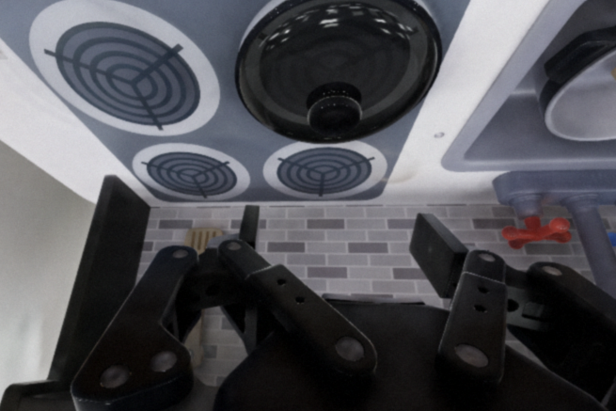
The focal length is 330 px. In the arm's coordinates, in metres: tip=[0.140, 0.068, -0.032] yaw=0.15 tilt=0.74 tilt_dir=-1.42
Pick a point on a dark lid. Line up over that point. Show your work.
Dark lid: at (341, 55)
Going straight down, the gripper lands at: (328, 123)
Gap right in the image ≈ 0.000 m
Gap up in the image ≈ 0.036 m
Image right, in the arm's axes = (cos(yaw), sin(yaw)) = (cos(0.15), sin(0.15)) = (0.989, 0.149)
Image up, in the arm's axes = (-sin(yaw), cos(yaw)) = (-0.149, 0.989)
Move = gap right × image right + gap up × image up = 0.000 × (0.989, 0.149) + 0.036 × (-0.149, 0.989) = (-0.005, 0.036) m
Goal = tip + move = (0.140, 0.068) + (-0.005, 0.036) = (0.135, 0.104) m
Length of the move = √((-0.005)² + 0.036²) = 0.036 m
Lined up before moving (within 0.02 m)? 0.036 ≥ 0.02, so no
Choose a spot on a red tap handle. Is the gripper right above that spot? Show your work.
Red tap handle: at (556, 226)
Going straight down, the gripper lands at: (328, 123)
Gap right in the image ≈ 0.199 m
Gap up in the image ≈ -0.093 m
Image right, in the arm's axes = (cos(yaw), sin(yaw)) = (cos(0.15), sin(0.15)) = (0.989, 0.149)
Image up, in the arm's axes = (-sin(yaw), cos(yaw)) = (-0.149, 0.989)
Move = gap right × image right + gap up × image up = 0.199 × (0.989, 0.149) + (-0.093) × (-0.149, 0.989) = (0.211, -0.062) m
Goal = tip + move = (0.140, 0.068) + (0.211, -0.062) = (0.351, 0.006) m
Length of the move = √(0.211² + (-0.062)²) = 0.220 m
Lined up (within 0.02 m)? 0.220 ≥ 0.02, so no
